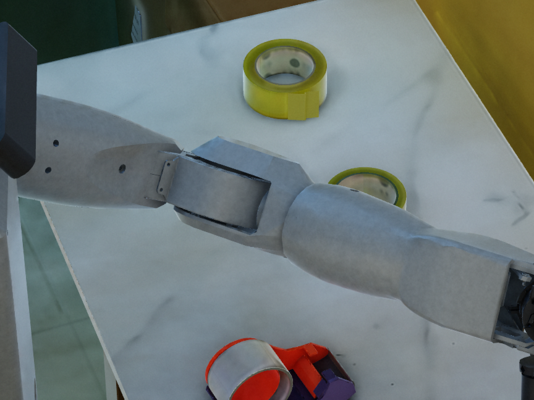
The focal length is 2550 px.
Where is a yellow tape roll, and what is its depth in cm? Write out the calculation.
Pixel: (311, 94)
Edges: (243, 79), (326, 79)
Apparent size = 326 − 243 = 83 px
Actual size ≈ 10.9 cm
Distance from the camera = focal length × actual size ÷ apparent size = 2550 × 10.9 ÷ 83 = 334.9 cm
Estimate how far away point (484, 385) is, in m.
2.997
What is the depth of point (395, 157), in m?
3.296
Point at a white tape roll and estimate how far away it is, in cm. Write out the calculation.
Pixel: (237, 358)
Edges: (210, 369), (287, 369)
Apparent size = 287 − 210 = 77 px
Actual size ≈ 8.9 cm
Distance from the camera = focal length × actual size ÷ apparent size = 2550 × 8.9 ÷ 77 = 294.7 cm
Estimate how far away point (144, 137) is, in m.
2.819
